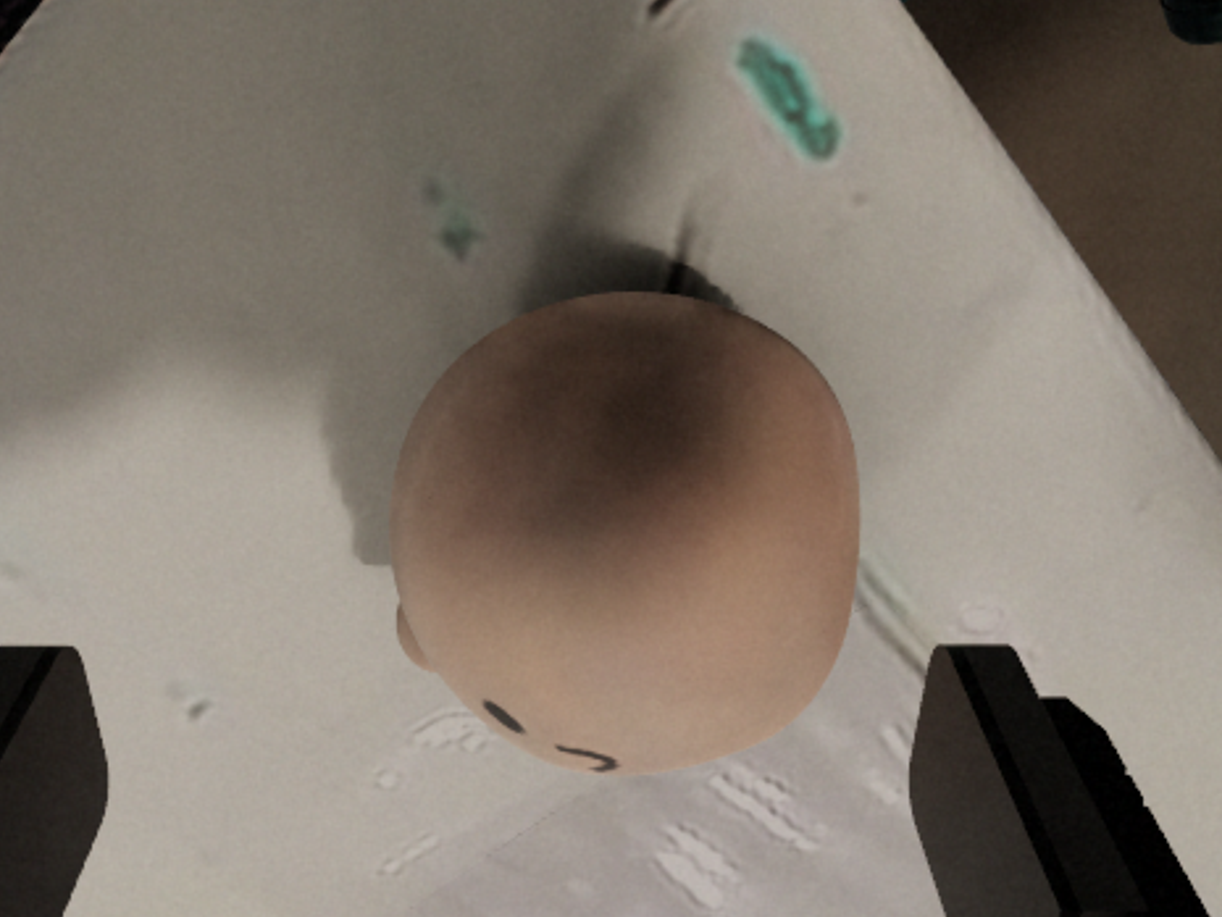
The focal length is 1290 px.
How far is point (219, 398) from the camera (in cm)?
27.5
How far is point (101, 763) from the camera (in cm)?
13.5
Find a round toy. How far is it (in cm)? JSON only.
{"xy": [658, 461], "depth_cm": 20.5}
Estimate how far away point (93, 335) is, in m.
0.268
